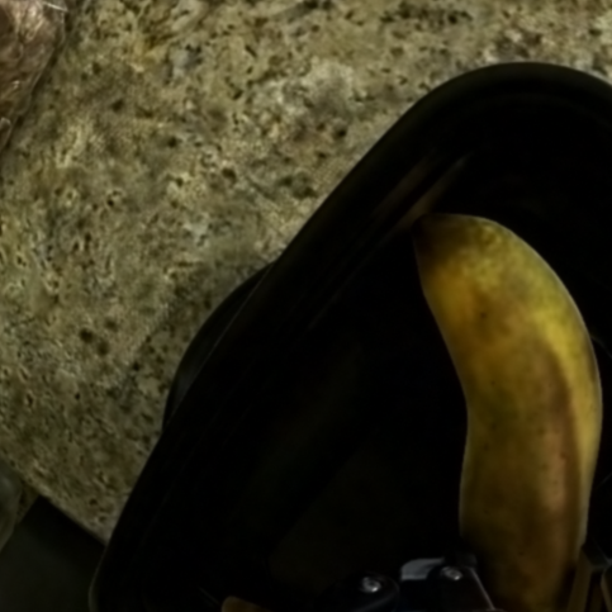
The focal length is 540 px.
Prompt: the point at (71, 191) or the point at (506, 365) nearer to camera
Response: point at (506, 365)

Prompt: Which would the camera see as farther away: the point at (492, 497) or the point at (546, 70)?
Response: point at (492, 497)

Prompt: How far off is the point at (89, 499) from whoever took this picture in metres? A rough figure will do. Leave out the unit.
Response: 0.28

